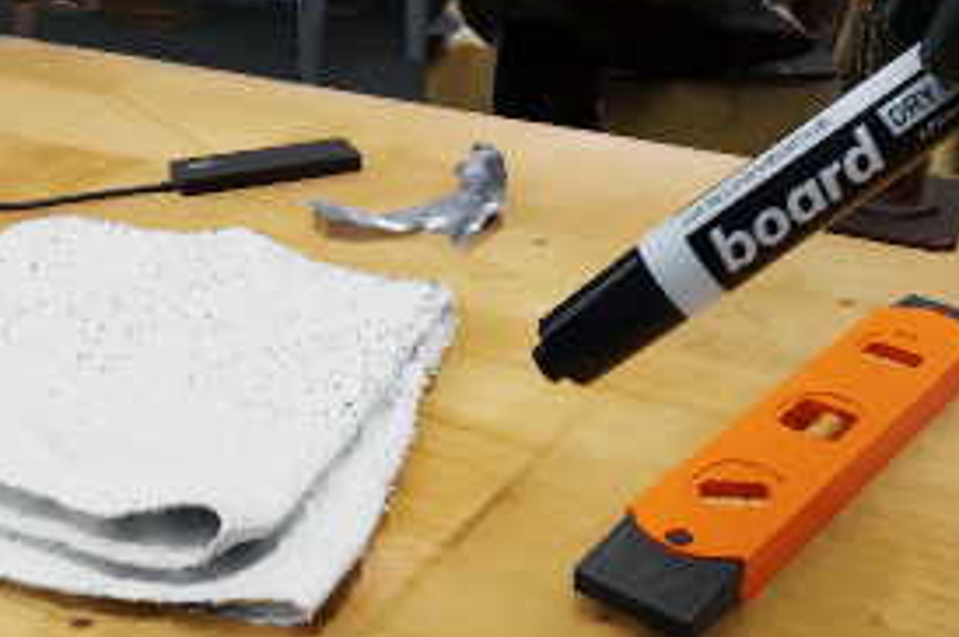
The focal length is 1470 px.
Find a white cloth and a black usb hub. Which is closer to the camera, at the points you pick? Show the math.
White cloth: pixel (61, 376), depth ≈ 52.2 cm
Black usb hub: pixel (295, 162), depth ≈ 72.6 cm
Depths: 52.2 < 72.6
Answer: white cloth
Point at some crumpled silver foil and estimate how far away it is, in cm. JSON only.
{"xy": [470, 197], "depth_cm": 69.7}
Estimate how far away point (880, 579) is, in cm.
43.9
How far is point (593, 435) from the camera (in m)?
0.512
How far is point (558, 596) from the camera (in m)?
0.429
